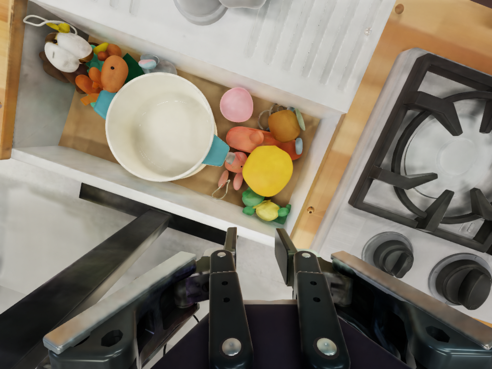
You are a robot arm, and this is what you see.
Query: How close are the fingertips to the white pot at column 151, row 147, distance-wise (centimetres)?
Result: About 22.0 cm
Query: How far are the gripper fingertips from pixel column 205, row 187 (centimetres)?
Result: About 17.1 cm
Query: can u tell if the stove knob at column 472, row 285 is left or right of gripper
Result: Right
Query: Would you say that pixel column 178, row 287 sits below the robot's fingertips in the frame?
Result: Yes
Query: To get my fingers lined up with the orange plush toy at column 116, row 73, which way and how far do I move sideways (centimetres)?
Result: Left 15.1 cm
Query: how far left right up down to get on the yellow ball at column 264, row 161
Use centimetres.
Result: Right 1.4 cm; up 4.9 cm
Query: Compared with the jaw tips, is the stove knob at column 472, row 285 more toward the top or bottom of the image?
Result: Bottom
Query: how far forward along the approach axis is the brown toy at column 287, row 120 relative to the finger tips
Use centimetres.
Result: About 12.5 cm
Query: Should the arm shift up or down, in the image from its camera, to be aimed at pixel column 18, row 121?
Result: Up
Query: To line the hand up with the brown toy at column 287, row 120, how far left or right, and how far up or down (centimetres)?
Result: Right 4.3 cm; up 9.6 cm
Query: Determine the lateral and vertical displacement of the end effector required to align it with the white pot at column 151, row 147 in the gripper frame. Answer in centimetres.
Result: Left 13.8 cm; up 6.3 cm
